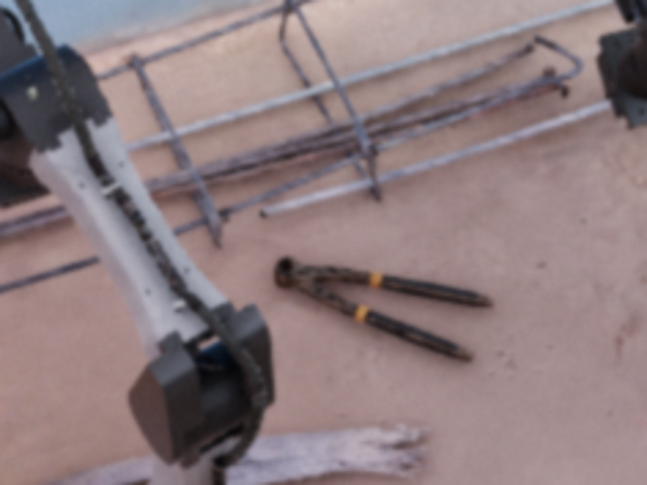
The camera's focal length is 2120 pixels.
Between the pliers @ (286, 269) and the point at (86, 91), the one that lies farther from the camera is the pliers @ (286, 269).
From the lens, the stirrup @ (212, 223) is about 2.08 m away.
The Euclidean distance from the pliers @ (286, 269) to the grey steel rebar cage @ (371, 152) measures 0.15 m.
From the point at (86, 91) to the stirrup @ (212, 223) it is 0.56 m.
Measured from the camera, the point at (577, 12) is 2.32 m away.
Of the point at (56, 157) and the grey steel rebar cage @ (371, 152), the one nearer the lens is the point at (56, 157).
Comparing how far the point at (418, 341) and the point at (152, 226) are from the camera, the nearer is the point at (152, 226).
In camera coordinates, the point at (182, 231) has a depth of 2.09 m.
